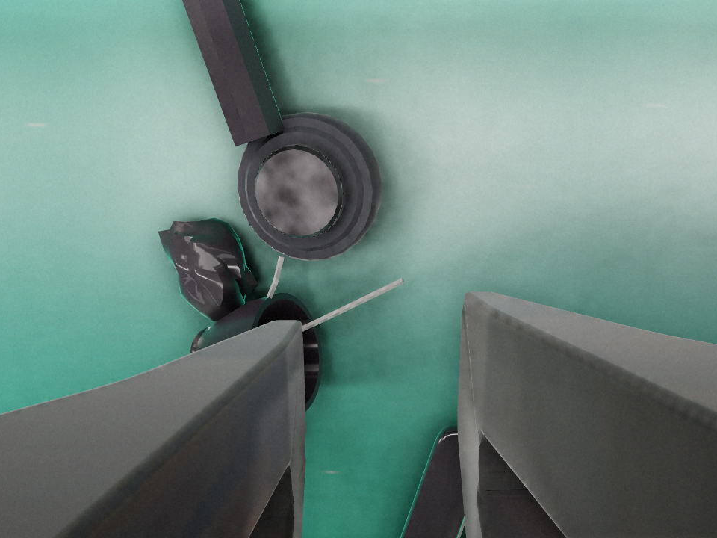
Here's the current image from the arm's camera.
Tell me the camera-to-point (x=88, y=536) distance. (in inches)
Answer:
1.0 inches
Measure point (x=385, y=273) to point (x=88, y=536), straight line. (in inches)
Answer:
3.1 inches
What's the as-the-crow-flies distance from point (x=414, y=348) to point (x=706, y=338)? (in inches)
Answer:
1.3 inches
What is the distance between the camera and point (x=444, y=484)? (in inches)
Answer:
4.2 inches
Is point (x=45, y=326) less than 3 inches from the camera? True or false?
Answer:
False
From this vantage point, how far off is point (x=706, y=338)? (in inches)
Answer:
4.0 inches
